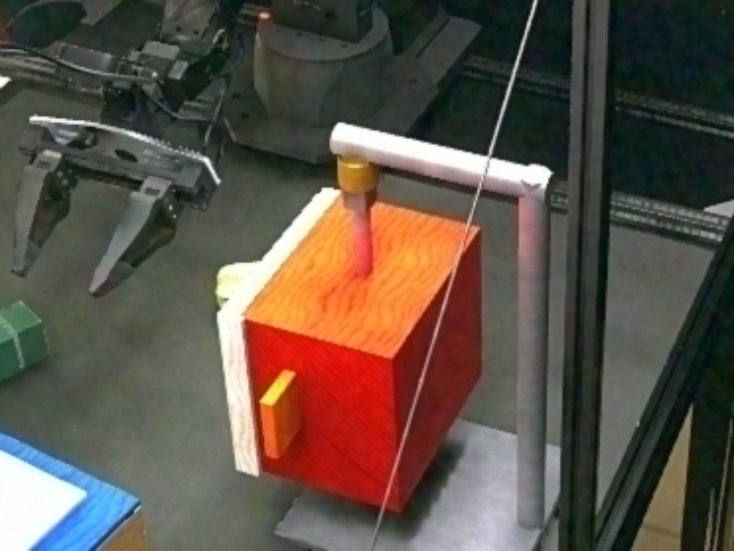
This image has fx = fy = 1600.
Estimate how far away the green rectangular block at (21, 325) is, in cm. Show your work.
Actual size ≈ 5.0 cm
Edge pixels: (11, 305), (40, 361)
Apparent size = √((40 - 11)² + (361 - 305)²) = 63 px
Distance from the camera = focal length · actual size / apparent size = 1600 · 5.0 / 63 = 127.0 cm
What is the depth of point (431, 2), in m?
1.67
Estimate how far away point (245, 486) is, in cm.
118.5
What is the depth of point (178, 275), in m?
1.38
